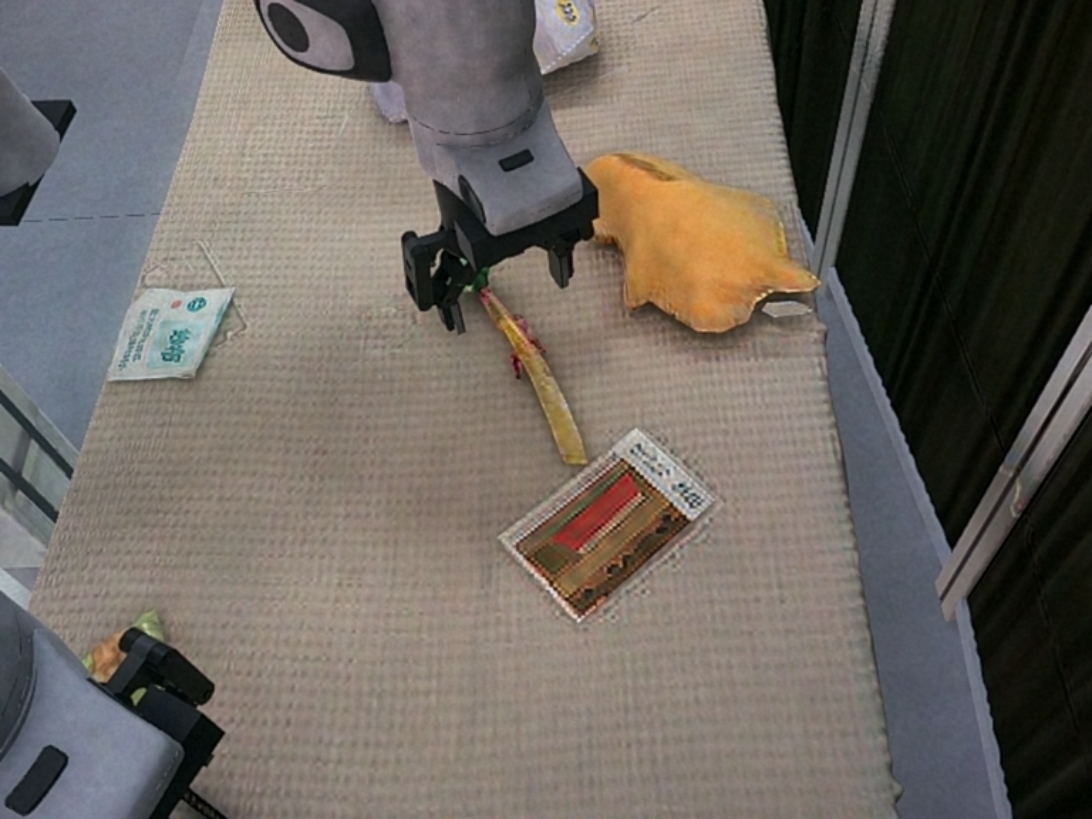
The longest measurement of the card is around 5.4 inches.
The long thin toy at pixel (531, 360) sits 31.8 inches from the camera.
